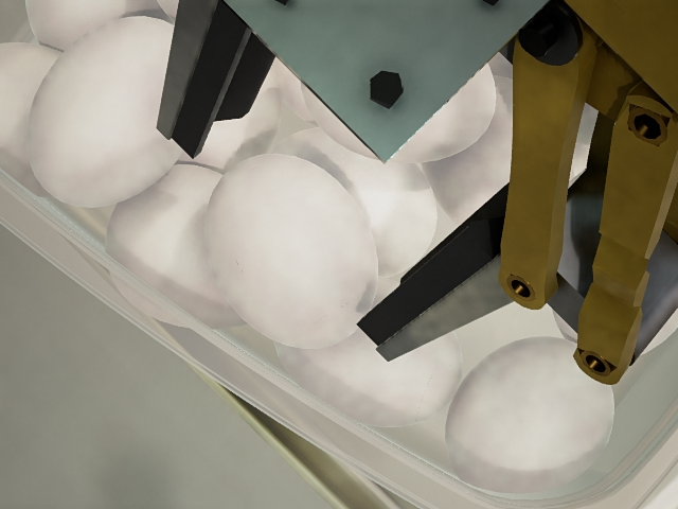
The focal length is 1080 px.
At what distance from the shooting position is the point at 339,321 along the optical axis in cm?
27.2

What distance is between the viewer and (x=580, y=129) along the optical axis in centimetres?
30.3

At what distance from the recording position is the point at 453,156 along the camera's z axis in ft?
1.040

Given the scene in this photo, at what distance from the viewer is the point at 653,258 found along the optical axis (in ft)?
0.634

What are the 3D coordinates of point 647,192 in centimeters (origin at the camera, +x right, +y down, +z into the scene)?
(4.3, -0.9, 15.1)

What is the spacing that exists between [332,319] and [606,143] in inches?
3.93

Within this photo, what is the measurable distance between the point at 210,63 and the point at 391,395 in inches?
4.43

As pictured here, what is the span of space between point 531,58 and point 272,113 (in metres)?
0.187

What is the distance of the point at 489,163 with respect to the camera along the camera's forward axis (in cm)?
31.2

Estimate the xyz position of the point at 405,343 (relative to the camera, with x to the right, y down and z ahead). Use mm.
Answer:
(15, 20, 247)

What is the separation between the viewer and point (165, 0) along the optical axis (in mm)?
312

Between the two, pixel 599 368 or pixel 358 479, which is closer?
pixel 599 368

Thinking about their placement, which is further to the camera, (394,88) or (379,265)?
(379,265)

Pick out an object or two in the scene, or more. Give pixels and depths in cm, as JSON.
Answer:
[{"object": "white egg", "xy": [298, 275], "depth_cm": 26.5}]

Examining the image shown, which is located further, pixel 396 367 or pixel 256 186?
pixel 396 367

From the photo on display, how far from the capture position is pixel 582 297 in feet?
0.613

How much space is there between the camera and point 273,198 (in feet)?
0.880

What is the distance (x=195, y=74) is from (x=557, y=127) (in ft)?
0.334
